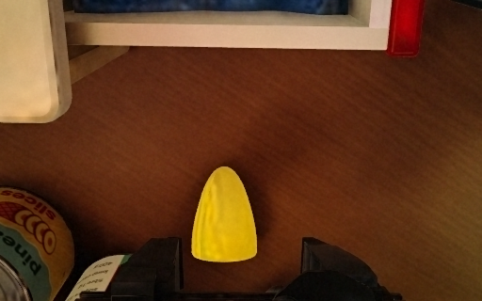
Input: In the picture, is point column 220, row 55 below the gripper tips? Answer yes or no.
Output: no
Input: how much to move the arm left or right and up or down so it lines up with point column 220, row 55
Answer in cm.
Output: left 1, up 8
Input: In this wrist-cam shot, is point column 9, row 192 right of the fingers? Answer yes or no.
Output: no
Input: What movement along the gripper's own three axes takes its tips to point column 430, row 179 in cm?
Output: right 9, up 2, forward 5
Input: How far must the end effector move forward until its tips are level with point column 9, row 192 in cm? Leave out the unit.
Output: 6
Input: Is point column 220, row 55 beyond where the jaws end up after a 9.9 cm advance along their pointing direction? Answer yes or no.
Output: no
